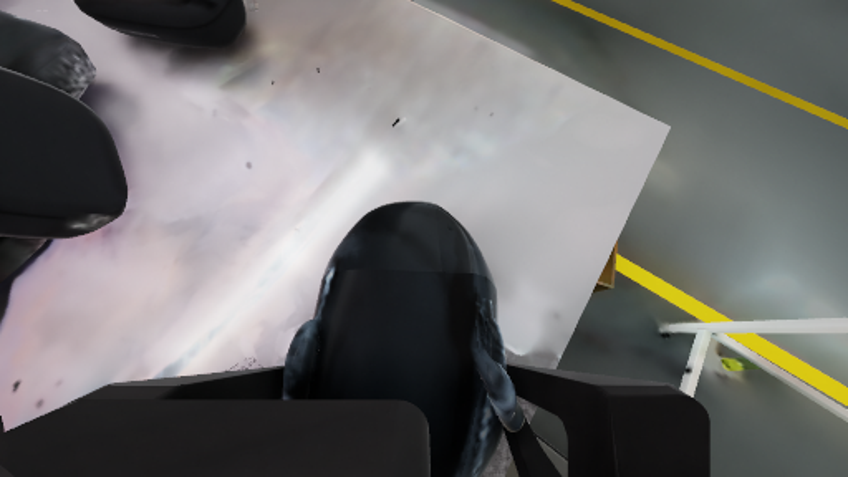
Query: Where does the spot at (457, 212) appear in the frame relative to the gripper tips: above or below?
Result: above
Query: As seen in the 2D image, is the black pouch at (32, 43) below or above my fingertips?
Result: above
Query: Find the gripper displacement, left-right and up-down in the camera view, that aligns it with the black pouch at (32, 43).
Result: 11.8 inches to the left; 8.6 inches up
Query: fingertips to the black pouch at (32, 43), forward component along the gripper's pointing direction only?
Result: 3.2 inches
